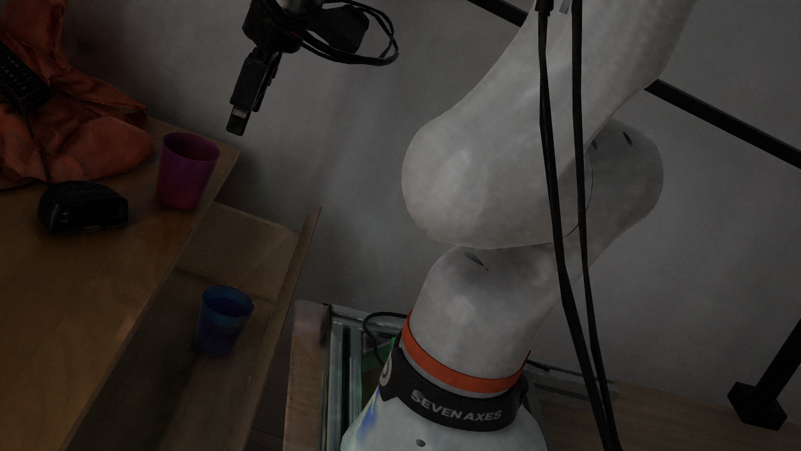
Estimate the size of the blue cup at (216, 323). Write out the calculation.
Actual size ~ 10.2 cm
Endpoints: (203, 351), (234, 288)
Apparent size = sqrt((234 - 203)**2 + (351 - 288)**2) = 70 px
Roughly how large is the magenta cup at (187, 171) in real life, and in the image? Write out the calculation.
Actual size ~ 10.4 cm
Endpoints: (182, 209), (193, 134)
Apparent size = sqrt((193 - 182)**2 + (209 - 134)**2) = 76 px
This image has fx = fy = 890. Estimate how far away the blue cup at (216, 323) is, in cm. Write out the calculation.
Distance from the camera = focal length * actual size / apparent size = 890 * 10.2 / 70 = 129.7 cm
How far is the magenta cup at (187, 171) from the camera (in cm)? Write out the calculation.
Distance from the camera = focal length * actual size / apparent size = 890 * 10.4 / 76 = 121.8 cm
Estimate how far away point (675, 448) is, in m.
1.145
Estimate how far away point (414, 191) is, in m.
0.657
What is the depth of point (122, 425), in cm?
112.4
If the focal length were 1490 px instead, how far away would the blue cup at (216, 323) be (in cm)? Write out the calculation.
Distance from the camera = focal length * actual size / apparent size = 1490 * 10.2 / 70 = 217.1 cm
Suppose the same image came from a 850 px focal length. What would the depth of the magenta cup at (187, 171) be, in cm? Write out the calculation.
Distance from the camera = focal length * actual size / apparent size = 850 * 10.4 / 76 = 116.3 cm
